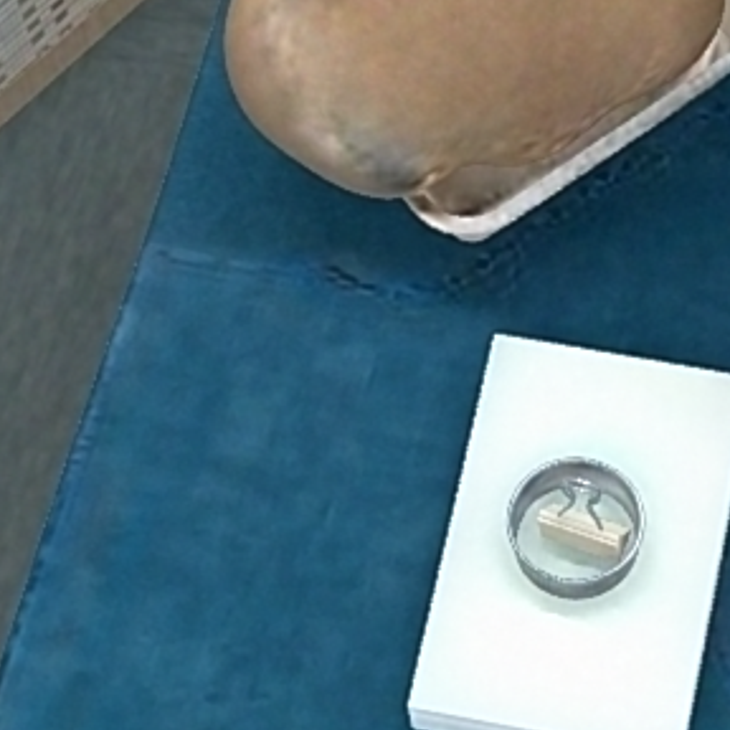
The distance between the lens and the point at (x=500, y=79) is 103.8 cm.
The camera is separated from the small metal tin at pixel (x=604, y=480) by 102.1 cm.
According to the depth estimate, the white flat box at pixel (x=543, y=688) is 99.7 cm from the camera.
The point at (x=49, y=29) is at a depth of 194.9 cm.
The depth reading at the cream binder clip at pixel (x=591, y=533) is 100.3 cm.
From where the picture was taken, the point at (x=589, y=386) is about 104.9 cm away.
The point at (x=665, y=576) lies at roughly 101.3 cm from the camera.
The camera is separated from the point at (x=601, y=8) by 104.6 cm.
